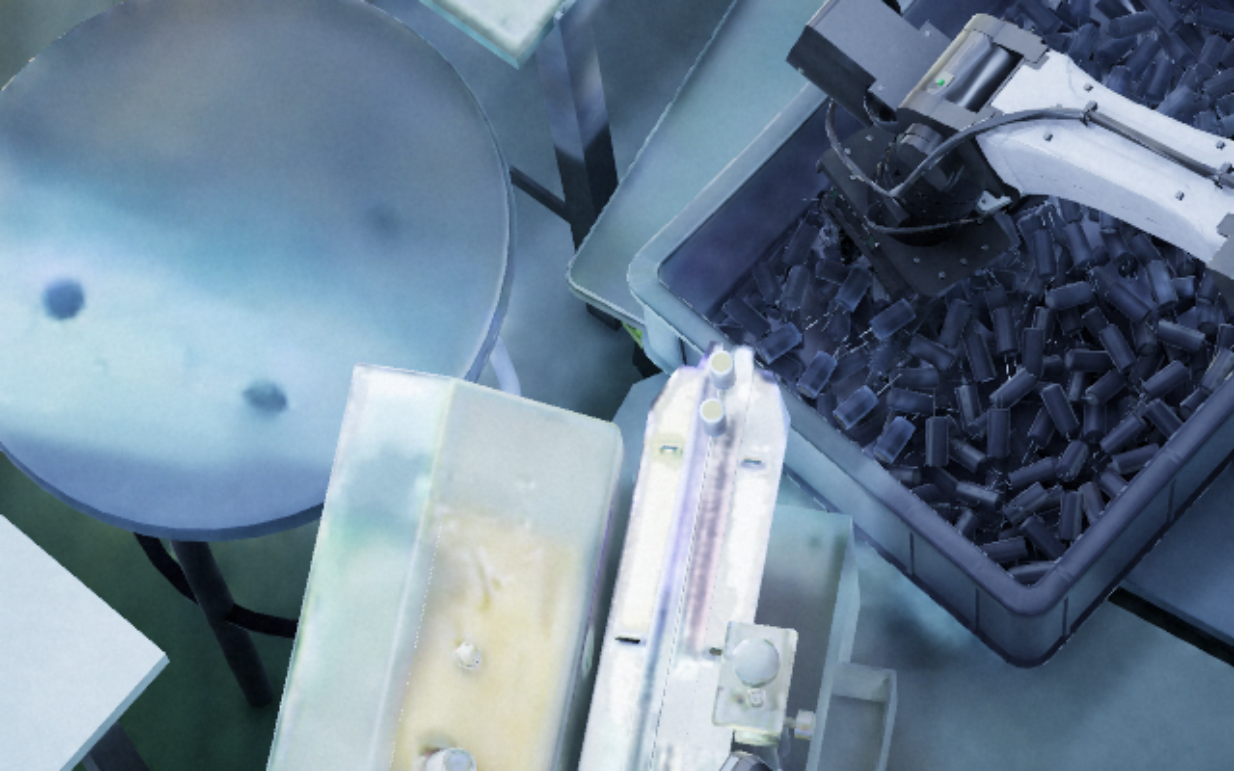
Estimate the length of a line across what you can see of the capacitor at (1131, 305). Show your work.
Physical size ≈ 2.9 cm
Opposite edges: (1108, 287), (1147, 318)
Apparent size = √((1147 - 1108)² + (318 - 287)²) = 50 px
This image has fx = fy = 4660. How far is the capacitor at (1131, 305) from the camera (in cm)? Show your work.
Distance = focal length × physical size / apparent size = 4660 × 2.9 / 50 = 270.3 cm
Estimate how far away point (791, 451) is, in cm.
264.1
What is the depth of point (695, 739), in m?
2.346
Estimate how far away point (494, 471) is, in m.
2.362
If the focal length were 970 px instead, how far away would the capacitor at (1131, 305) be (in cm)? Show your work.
Distance = focal length × physical size / apparent size = 970 × 2.9 / 50 = 56.3 cm
